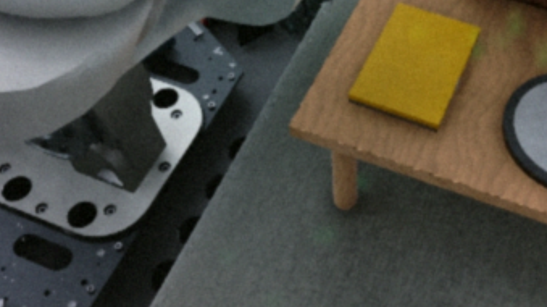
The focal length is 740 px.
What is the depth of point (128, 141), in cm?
66.4
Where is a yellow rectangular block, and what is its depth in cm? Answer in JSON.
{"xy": [430, 78], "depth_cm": 37.9}
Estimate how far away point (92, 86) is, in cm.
16.8
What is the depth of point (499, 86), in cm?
38.5
